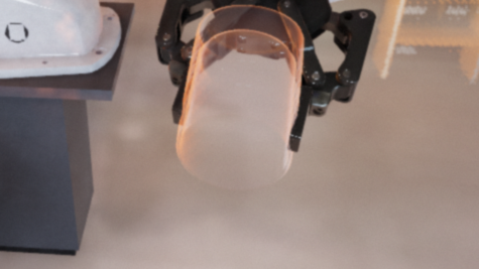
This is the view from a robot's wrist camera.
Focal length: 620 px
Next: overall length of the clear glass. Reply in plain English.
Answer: About 11.3 cm, I think.
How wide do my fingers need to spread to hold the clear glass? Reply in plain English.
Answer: Somewhere near 6.8 cm.
